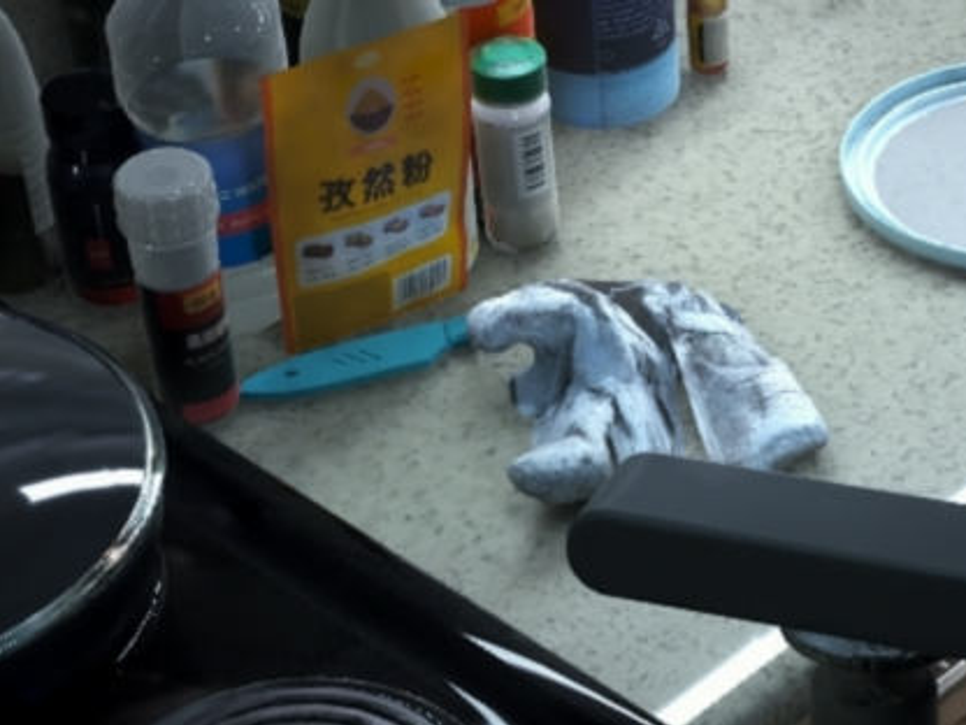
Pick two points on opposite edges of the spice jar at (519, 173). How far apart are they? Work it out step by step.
Physical size ≈ 3.9 cm
Endpoints: (481, 176), (554, 171)
Apparent size = sqrt((554 - 481)^2 + (176 - 171)^2) = 73 px
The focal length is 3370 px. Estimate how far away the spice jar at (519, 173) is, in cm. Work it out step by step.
Distance = focal length * physical size / apparent size = 3370 * 3.9 / 73 = 180.0 cm
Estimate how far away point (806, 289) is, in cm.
175.4
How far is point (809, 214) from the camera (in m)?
1.805
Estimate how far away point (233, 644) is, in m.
1.486
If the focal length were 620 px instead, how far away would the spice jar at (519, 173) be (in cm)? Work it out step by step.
Distance = focal length * physical size / apparent size = 620 * 3.9 / 73 = 33.1 cm
